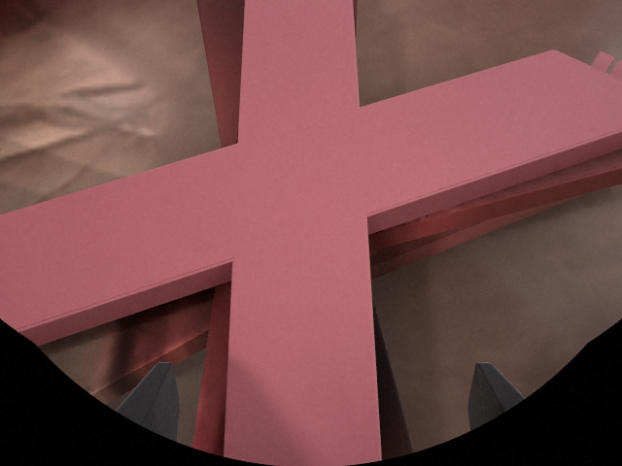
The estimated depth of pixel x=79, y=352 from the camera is 18 cm.
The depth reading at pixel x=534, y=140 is 19 cm.
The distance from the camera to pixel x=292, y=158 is 19 cm.
